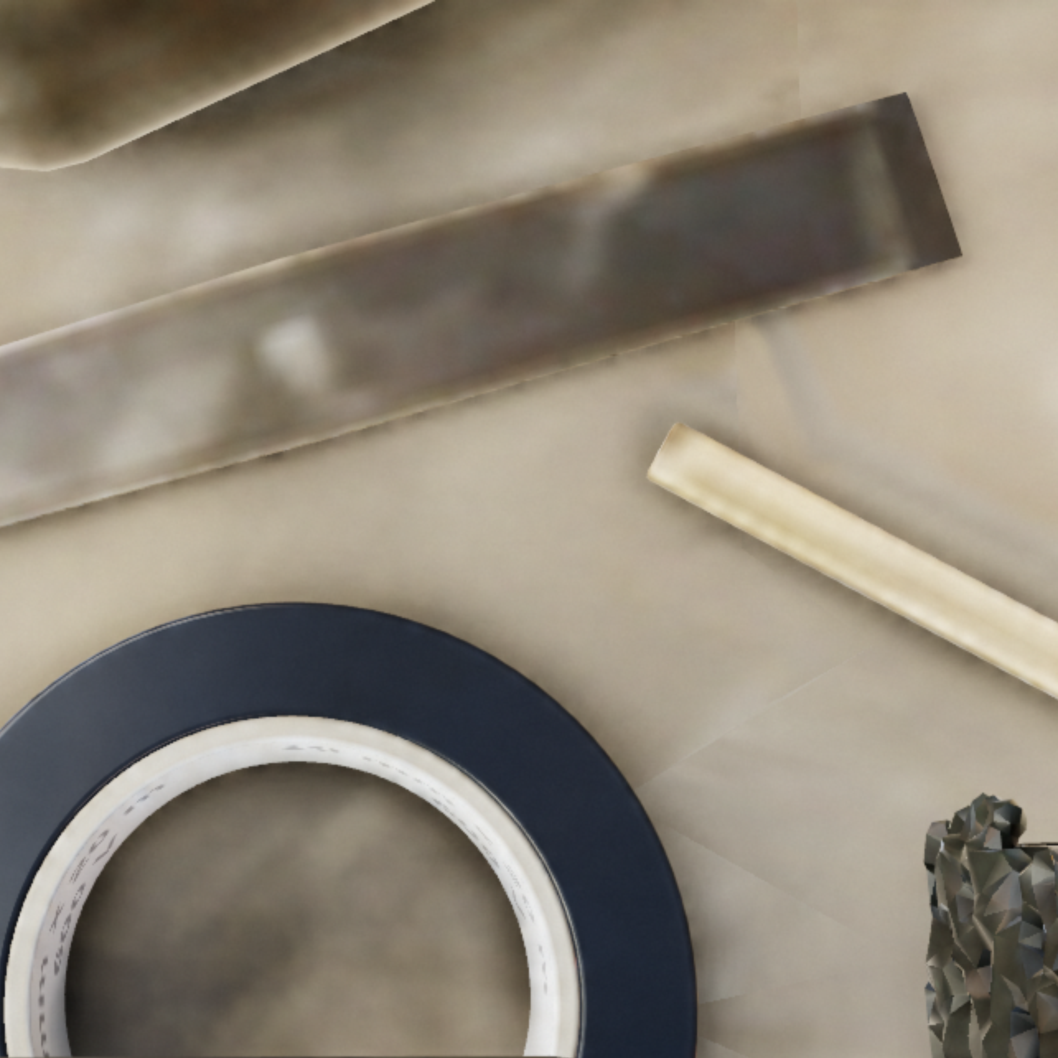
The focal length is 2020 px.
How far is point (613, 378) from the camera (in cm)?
16.6
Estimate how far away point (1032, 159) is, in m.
0.169
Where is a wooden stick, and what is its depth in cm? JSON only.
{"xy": [781, 501], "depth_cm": 16.1}
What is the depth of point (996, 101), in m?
0.169
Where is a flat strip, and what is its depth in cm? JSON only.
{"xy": [71, 449], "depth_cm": 16.3}
